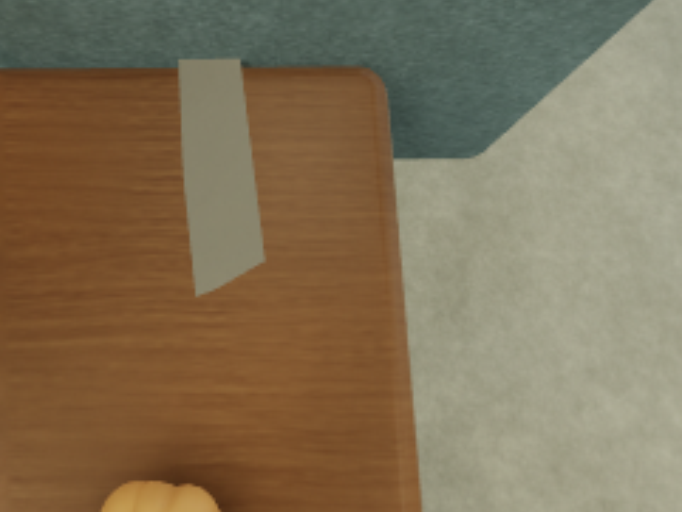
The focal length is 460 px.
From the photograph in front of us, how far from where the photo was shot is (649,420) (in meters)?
0.925

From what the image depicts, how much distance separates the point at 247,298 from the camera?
0.567 ft

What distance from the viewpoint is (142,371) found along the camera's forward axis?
0.162 meters

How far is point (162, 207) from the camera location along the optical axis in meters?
0.173

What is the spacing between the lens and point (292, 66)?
200 mm

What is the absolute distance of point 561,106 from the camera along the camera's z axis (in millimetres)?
1022

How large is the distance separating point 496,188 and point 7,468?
0.934m

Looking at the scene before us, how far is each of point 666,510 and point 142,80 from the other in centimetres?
105.5

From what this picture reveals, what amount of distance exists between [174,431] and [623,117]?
3.720 ft

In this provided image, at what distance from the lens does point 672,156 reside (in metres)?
1.037

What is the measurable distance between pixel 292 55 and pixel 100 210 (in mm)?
106

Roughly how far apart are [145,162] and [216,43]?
0.058m

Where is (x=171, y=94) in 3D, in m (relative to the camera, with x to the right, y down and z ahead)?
(-0.077, -0.071, 0.182)

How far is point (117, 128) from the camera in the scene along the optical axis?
175mm

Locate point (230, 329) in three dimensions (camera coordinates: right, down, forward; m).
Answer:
(-0.045, 0.027, 0.170)

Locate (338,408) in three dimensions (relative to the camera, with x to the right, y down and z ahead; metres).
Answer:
(-0.005, 0.054, 0.172)

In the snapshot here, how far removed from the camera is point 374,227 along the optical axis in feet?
0.612
